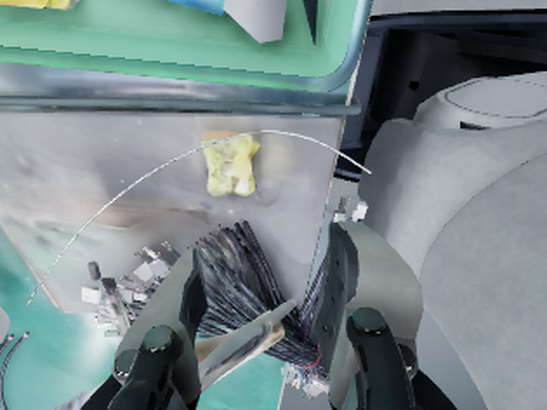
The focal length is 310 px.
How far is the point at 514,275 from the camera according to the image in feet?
0.67

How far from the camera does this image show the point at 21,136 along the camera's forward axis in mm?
202

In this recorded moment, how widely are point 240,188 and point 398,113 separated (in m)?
0.62

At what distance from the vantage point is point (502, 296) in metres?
0.21

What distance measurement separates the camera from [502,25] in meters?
0.57

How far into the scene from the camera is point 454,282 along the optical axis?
0.814 feet

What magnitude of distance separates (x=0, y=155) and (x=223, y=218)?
153 mm

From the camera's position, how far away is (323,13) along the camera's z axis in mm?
178

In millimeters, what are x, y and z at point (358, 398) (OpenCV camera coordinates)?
(18, 42, 62)

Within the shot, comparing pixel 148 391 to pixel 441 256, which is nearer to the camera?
pixel 148 391

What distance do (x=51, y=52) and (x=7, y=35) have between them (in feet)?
0.09

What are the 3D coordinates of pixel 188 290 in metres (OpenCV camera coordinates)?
(-0.029, 0.030, 0.099)

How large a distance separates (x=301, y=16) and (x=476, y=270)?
0.675 ft

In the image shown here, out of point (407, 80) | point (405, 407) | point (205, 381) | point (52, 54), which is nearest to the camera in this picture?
point (405, 407)

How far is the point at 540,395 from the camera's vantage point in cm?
17.3

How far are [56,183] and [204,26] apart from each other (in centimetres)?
14.8

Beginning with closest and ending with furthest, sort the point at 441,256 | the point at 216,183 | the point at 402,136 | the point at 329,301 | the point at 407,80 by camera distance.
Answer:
the point at 329,301 < the point at 216,183 < the point at 441,256 < the point at 402,136 < the point at 407,80

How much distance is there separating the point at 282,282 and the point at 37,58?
0.23 m

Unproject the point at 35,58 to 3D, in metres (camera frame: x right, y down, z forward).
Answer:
(-0.118, -0.069, 0.162)

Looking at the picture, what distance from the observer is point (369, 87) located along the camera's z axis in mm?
728

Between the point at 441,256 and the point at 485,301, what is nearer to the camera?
the point at 485,301

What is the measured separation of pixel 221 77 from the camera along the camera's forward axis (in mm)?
170

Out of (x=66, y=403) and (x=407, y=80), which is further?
(x=407, y=80)
